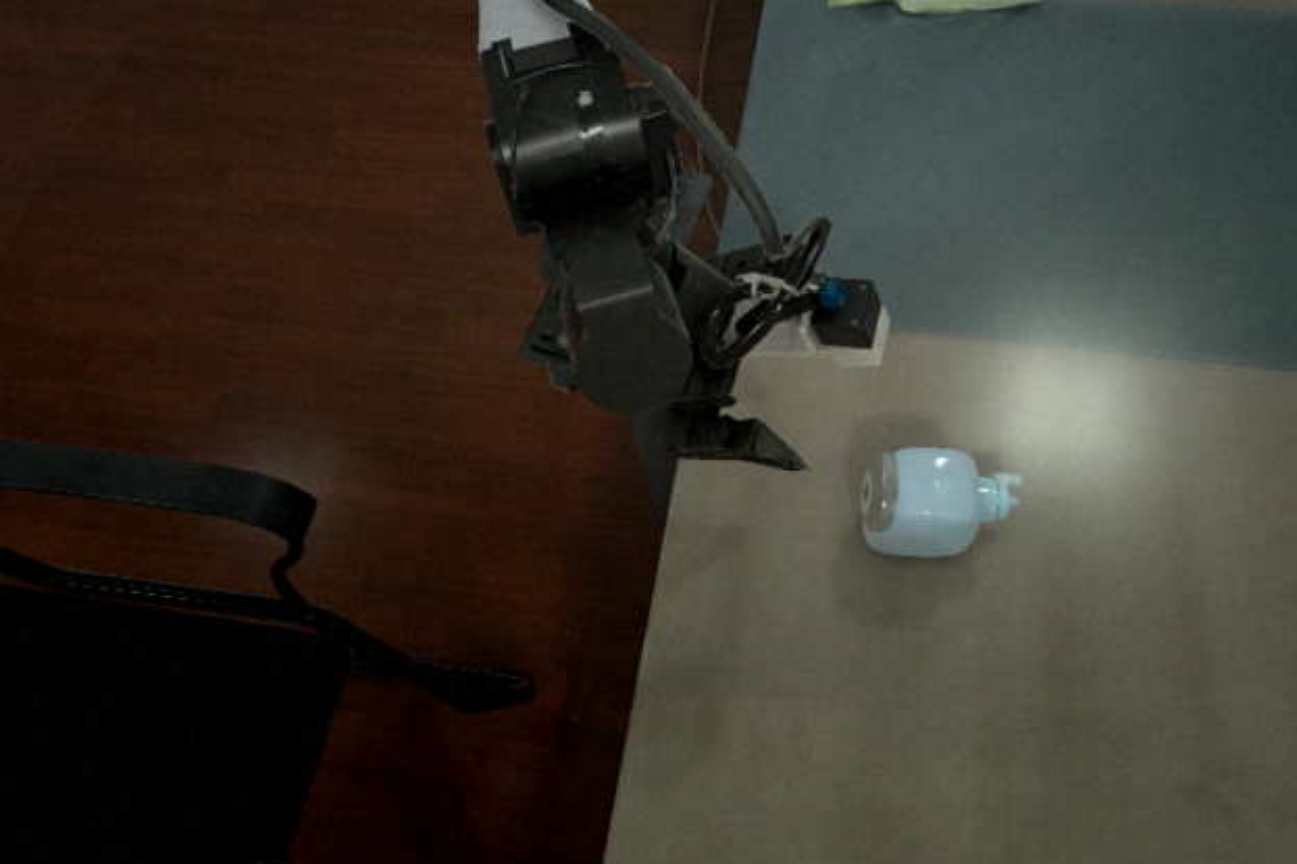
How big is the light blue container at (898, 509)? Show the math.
Actual size: about 10.7 cm
Opposite edges: (861, 502), (1018, 502)
Size in pixels = 1018 - 861 = 157 px
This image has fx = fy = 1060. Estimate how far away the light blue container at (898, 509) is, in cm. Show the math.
Distance from the camera = focal length * actual size / size in pixels = 1060 * 10.7 / 157 = 72.2 cm
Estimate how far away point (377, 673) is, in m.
1.47
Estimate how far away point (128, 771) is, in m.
1.01
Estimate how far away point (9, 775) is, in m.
1.01
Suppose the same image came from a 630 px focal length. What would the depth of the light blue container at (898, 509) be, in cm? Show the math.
Distance from the camera = focal length * actual size / size in pixels = 630 * 10.7 / 157 = 42.9 cm
